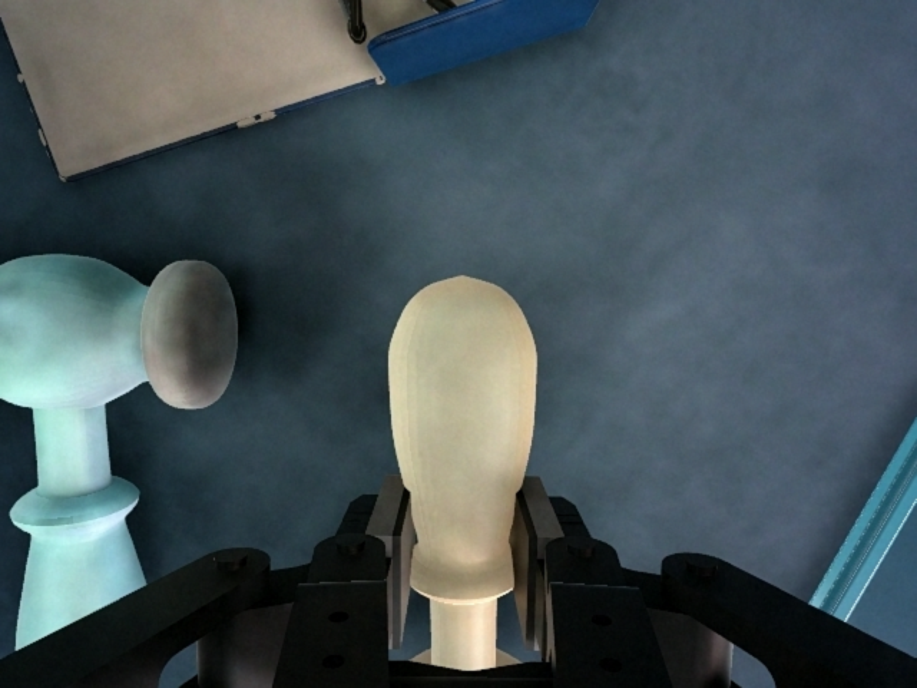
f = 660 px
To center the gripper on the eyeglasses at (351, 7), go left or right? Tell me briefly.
Left, judging by the image.

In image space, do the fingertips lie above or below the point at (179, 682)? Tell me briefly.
The fingertips appear above the point at (179, 682) in the 2D image.

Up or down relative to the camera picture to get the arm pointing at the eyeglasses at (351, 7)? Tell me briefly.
It has to go up to point at the eyeglasses at (351, 7).

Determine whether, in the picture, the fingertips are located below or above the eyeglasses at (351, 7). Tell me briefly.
In the picture, the fingertips are below the eyeglasses at (351, 7).

